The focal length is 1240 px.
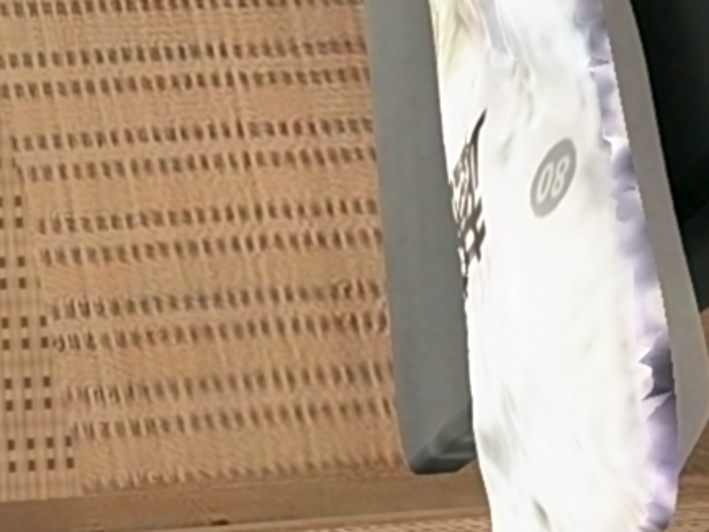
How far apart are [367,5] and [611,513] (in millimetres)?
605

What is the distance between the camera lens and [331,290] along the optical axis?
987 millimetres

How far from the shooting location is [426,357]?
538 millimetres

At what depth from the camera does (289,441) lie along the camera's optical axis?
0.980 meters

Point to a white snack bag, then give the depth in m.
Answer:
[523,25], 0.188 m

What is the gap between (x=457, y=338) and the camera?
436mm

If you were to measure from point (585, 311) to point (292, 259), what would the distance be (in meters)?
0.827

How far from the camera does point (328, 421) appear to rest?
98.2 centimetres

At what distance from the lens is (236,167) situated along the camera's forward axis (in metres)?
0.988

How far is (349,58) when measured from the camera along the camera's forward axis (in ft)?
3.261

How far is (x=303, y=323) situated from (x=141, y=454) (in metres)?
0.160

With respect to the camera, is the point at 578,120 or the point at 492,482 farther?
the point at 492,482

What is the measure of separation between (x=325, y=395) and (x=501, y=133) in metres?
0.797

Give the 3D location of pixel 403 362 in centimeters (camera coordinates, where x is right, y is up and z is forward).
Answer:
(2.6, -5.0, 64.6)

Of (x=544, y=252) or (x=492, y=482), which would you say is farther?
(x=492, y=482)

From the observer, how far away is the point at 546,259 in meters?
0.174

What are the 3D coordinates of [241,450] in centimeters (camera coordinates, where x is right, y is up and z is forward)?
(-8.7, -14.4, 97.8)
